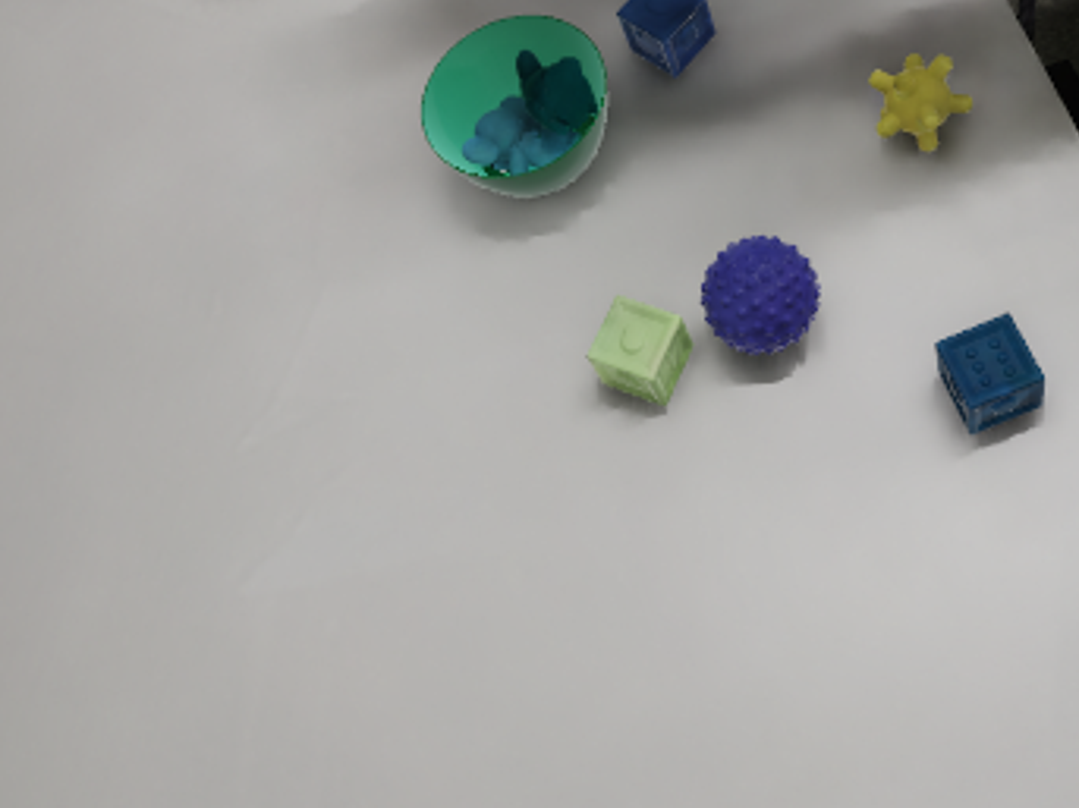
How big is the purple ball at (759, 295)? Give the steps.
Physical size ≈ 8.4 cm
Edge pixels: (701, 295), (820, 295)
Apparent size = 820 - 701 = 119 px
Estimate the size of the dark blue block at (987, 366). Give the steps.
Physical size ≈ 7.2 cm
Edge pixels: (971, 327), (1009, 419)
Apparent size = √((1009 - 971)² + (419 - 327)²) = 100 px
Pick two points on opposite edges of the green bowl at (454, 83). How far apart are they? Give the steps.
Physical size ≈ 14.9 cm
Edge pixels: (422, 106), (606, 106)
Apparent size = 606 - 422 = 184 px
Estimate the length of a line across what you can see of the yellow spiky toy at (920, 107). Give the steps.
Physical size ≈ 6.4 cm
Edge pixels: (903, 69), (937, 143)
Apparent size = √((937 - 903)² + (143 - 69)²) = 81 px
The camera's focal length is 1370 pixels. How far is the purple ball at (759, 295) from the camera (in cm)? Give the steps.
Distance = focal length · physical size / apparent size = 1370 · 8.4 / 119 = 96.7 cm
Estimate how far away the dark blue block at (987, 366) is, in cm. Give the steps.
Distance = focal length · physical size / apparent size = 1370 · 7.2 / 100 = 98.6 cm
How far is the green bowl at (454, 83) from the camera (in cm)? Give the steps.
Distance = focal length · physical size / apparent size = 1370 · 14.9 / 184 = 110.9 cm
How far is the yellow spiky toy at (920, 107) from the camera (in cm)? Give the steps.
Distance = focal length · physical size / apparent size = 1370 · 6.4 / 81 = 108.2 cm
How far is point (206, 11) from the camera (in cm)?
130.8
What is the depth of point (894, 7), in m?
1.116
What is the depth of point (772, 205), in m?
1.065
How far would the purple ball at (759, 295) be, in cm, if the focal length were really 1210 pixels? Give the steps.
Distance = focal length · physical size / apparent size = 1210 · 8.4 / 119 = 85.4 cm
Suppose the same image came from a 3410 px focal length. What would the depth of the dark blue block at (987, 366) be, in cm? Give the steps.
Distance = focal length · physical size / apparent size = 3410 · 7.2 / 100 = 245.5 cm
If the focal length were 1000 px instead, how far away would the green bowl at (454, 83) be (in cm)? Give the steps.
Distance = focal length · physical size / apparent size = 1000 · 14.9 / 184 = 81.0 cm
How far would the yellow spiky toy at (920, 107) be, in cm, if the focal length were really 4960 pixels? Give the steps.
Distance = focal length · physical size / apparent size = 4960 · 6.4 / 81 = 391.9 cm
